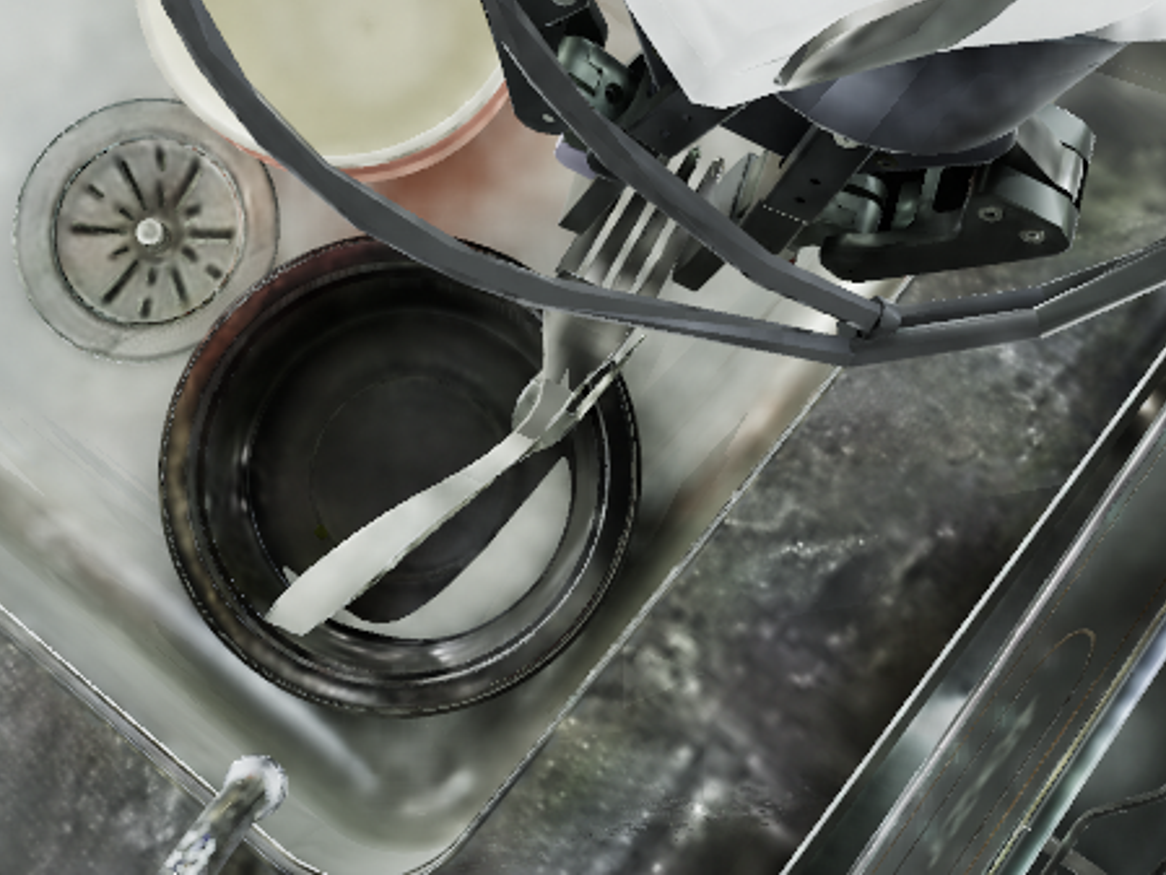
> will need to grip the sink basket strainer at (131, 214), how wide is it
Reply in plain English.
To fit around the sink basket strainer at (131, 214), the fingers should spread 3.2in.
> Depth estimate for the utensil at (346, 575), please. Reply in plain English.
The range from the camera to the utensil at (346, 575) is 17.5in.
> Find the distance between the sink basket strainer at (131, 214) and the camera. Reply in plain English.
Relative to the camera, the sink basket strainer at (131, 214) sits at a depth of 26.9in.
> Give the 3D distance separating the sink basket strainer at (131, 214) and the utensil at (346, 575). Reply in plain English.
The utensil at (346, 575) lies at a distance from the sink basket strainer at (131, 214) of about 11.7in.
